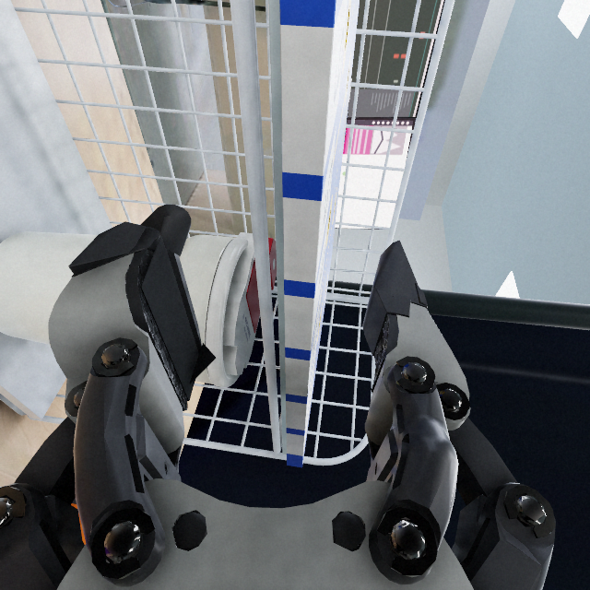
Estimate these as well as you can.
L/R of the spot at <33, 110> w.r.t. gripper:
left
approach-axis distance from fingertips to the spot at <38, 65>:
170mm
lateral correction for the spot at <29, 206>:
left
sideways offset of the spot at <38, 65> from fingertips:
left 156mm
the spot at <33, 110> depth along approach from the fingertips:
150mm
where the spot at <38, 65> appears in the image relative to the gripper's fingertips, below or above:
above
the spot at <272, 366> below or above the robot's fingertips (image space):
below
